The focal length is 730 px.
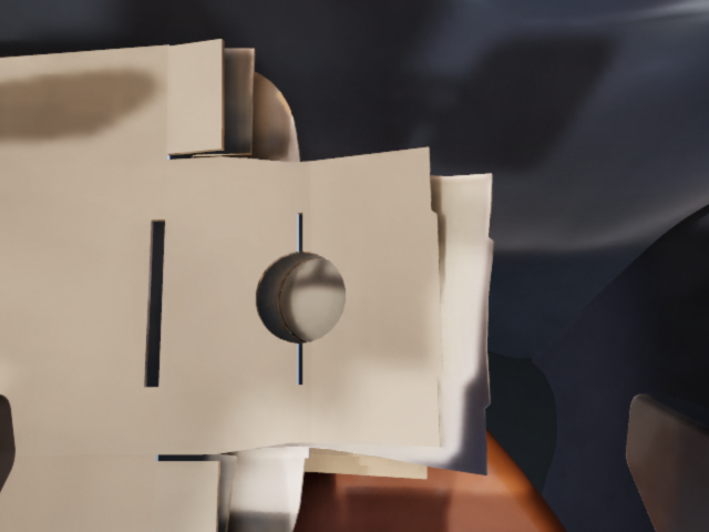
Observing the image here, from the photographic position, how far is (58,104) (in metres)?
0.188

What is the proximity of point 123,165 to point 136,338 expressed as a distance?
0.145 ft

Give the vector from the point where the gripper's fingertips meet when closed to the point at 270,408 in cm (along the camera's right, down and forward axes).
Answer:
(-1.4, 0.9, 6.5)

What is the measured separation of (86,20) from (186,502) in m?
0.184

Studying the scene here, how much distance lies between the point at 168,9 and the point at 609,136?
21.9 cm

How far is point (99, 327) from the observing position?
176 millimetres

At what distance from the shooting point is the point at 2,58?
19.2 cm

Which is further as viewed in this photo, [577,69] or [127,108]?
[577,69]

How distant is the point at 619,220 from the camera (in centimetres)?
51.2

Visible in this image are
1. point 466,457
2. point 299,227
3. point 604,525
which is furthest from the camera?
point 604,525

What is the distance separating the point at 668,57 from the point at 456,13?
9.3 cm

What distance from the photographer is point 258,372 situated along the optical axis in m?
0.169

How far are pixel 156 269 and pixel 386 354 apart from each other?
0.064 metres

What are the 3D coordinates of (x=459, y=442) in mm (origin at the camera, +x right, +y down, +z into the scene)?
(23, 38, 159)

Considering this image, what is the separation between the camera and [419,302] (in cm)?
16.6

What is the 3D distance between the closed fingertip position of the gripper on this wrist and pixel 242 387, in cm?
7.0

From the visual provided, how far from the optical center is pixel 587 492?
0.655 meters

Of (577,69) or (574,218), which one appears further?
(574,218)

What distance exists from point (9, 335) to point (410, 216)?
0.336 ft

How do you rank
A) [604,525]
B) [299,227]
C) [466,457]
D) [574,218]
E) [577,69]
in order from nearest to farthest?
1. [466,457]
2. [299,227]
3. [577,69]
4. [574,218]
5. [604,525]

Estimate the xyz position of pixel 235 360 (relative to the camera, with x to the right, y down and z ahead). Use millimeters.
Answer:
(-28, 22, 171)

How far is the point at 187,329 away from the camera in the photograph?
0.173 metres

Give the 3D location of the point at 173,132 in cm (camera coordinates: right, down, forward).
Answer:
(-4.6, -3.4, 18.3)

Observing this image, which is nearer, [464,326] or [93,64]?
[464,326]

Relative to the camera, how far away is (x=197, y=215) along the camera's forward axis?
17.9 centimetres

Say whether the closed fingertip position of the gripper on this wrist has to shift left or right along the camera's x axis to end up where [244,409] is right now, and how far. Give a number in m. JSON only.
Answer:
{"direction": "left", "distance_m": 0.021}

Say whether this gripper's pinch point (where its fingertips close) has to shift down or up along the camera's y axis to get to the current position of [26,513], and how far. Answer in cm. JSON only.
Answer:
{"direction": "down", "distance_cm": 3.4}
